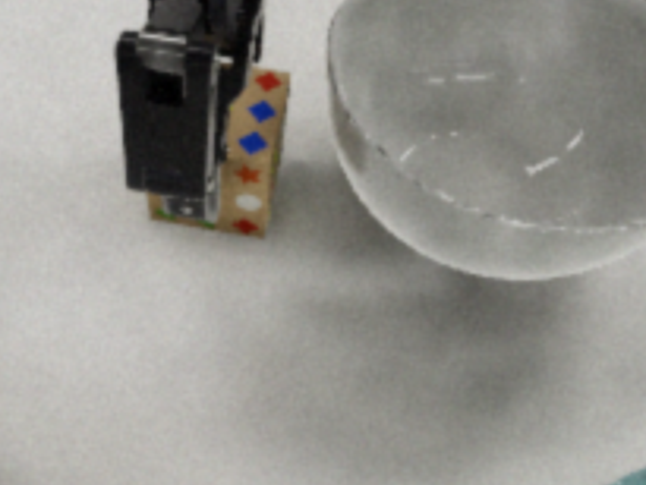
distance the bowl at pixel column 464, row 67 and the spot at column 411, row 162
5.7cm
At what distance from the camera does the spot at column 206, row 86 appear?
18.1cm
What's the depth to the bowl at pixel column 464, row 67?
35.1cm
